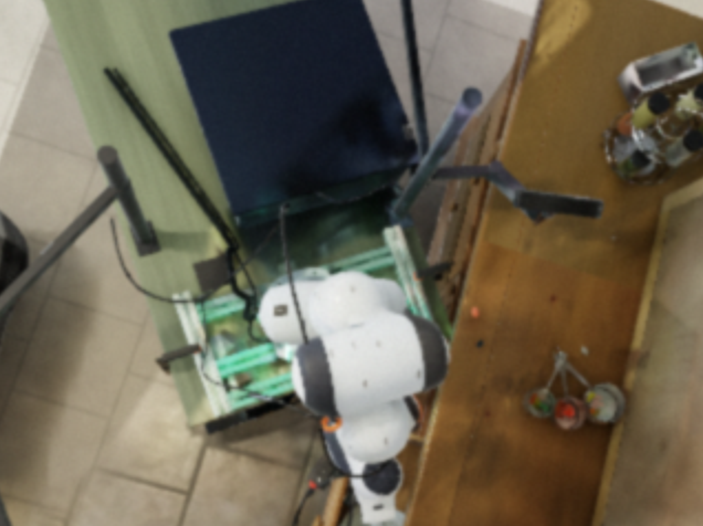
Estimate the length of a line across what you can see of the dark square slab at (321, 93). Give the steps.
True span ≈ 40.5 cm
Opposite edges: (203, 136), (388, 70)
Span in pixels = sqrt((388 - 203)^2 + (136 - 70)^2) = 196 px
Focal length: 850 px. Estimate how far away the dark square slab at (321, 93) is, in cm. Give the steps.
Depth = focal length * true span / span in pixels = 850 * 40.5 / 196 = 175.6 cm
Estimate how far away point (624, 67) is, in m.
1.956
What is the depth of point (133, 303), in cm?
255.0
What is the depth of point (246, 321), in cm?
183.2
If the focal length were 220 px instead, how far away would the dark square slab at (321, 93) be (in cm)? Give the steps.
Depth = focal length * true span / span in pixels = 220 * 40.5 / 196 = 45.5 cm
